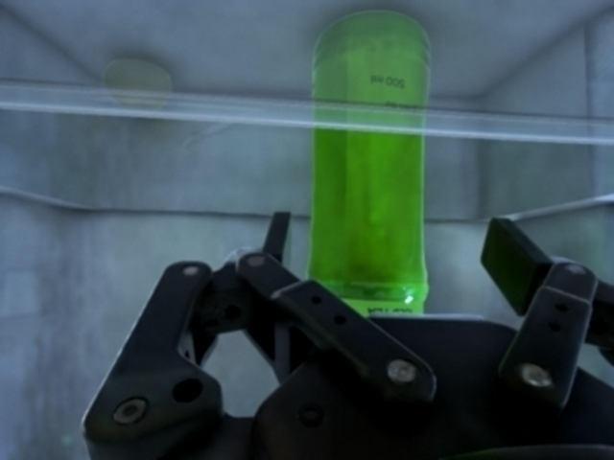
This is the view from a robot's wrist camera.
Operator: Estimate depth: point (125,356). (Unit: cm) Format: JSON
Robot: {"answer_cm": 8.2}
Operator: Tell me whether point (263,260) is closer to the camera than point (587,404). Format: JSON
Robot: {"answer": false}
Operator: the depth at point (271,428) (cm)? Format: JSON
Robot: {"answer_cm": 7.0}
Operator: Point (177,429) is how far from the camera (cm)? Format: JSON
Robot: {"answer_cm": 6.9}
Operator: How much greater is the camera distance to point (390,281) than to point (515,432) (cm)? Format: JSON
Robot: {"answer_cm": 11.2}
